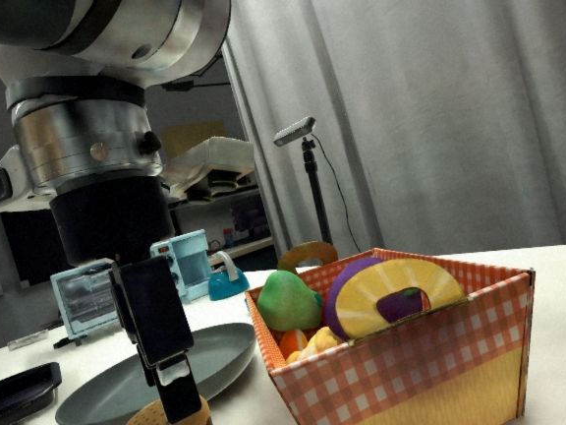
Along the optical axis, the blue kettle @ (230,281) is offset behind the black grill tray @ (10,392) by 0.314 m.
Measured from the camera, the surface at (501,369) is 0.230 m away.
Judging by eye, the green plush pear @ (296,305) is 0.384 m from the camera.
Looking at the surface at (46,351) and the surface at (131,401), the one further back is the surface at (46,351).
The distance from the camera to the surface at (301,346) is 0.378 m.
The camera's distance to the surface at (149,31) comes out to 0.205 m.
